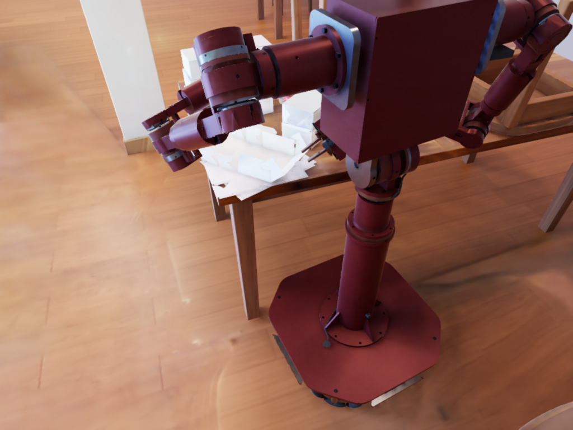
1. I'd like the distance from the camera to the flat cardboard sheet located at (x=218, y=174).
Approximately 4.2 ft.
2. Which object, the surface at (x=347, y=54) or the surface at (x=332, y=197), has more distance to the camera?
The surface at (x=332, y=197) is the more distant one.
3. Quick sanity check: the surface at (x=132, y=284) more than 10 ft out from the camera? Answer yes or no.
No
4. depth of the surface at (x=148, y=43)
Its depth is about 7.6 ft.
5. Checking: how far is the surface at (x=541, y=108) from my camera right now?
4.7 ft, roughly.
6. whats closer to the camera the surface at (x=242, y=77) or the surface at (x=482, y=298)
That would be the surface at (x=242, y=77).
7. Tell me the distance between the flat cardboard sheet located at (x=218, y=174) and the surface at (x=148, y=43).
Approximately 4.8 ft.
